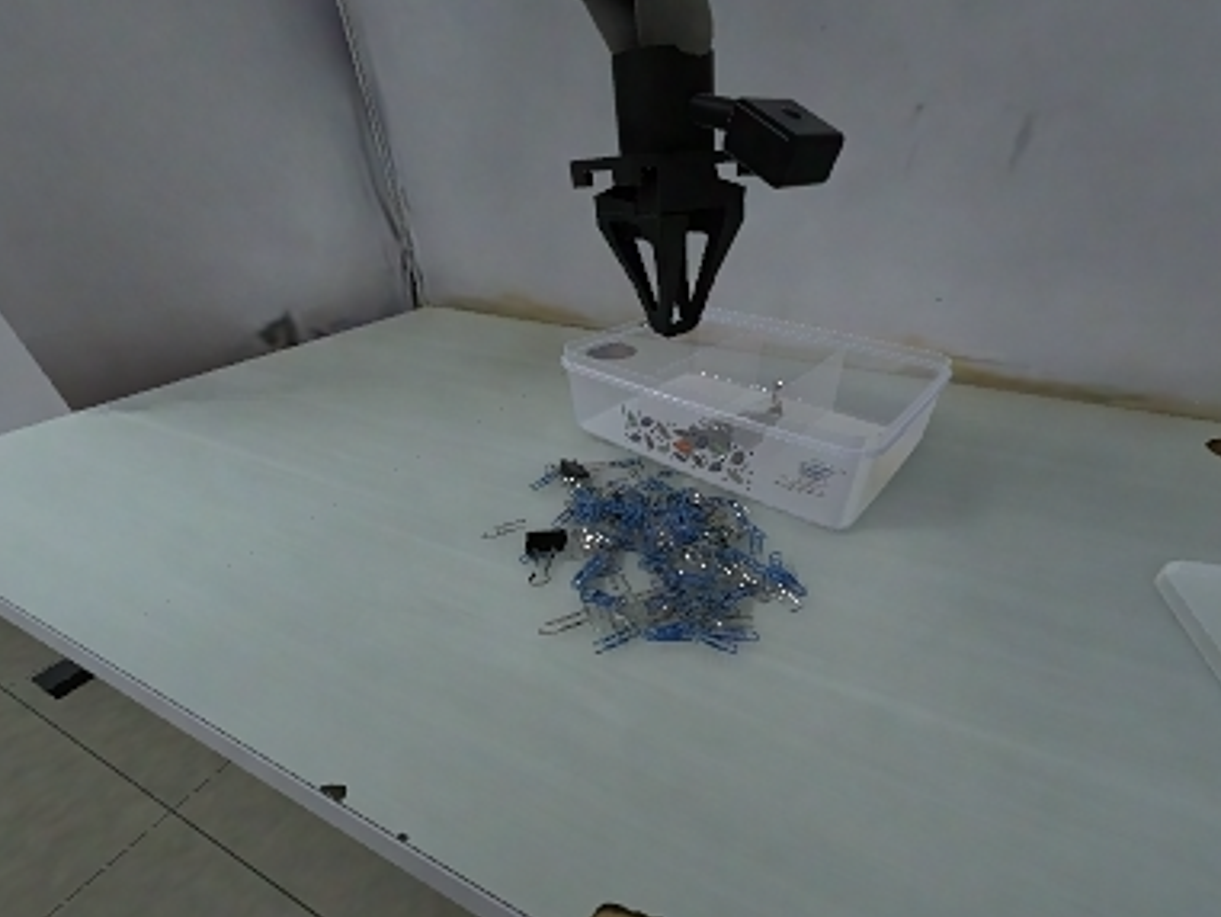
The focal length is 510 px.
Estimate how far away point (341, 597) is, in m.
0.299
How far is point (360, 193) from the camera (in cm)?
70.0
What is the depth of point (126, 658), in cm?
26.2
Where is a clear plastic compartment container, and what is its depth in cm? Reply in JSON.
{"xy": [812, 466], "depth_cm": 33.4}
